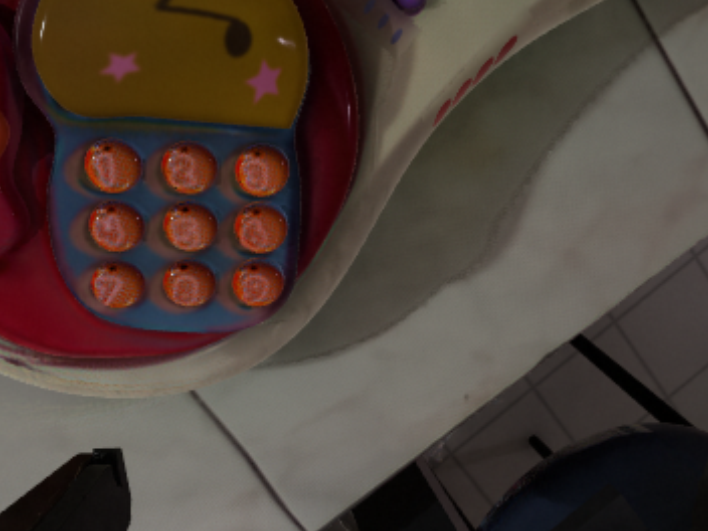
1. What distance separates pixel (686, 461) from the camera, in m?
around 0.804 m
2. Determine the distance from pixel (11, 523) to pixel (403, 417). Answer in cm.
around 30.8 cm
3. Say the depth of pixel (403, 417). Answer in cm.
around 38.1 cm
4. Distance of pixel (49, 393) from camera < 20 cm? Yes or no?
no
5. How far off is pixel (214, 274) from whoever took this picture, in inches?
around 10.5 in
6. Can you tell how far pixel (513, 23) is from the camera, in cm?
around 28.1 cm
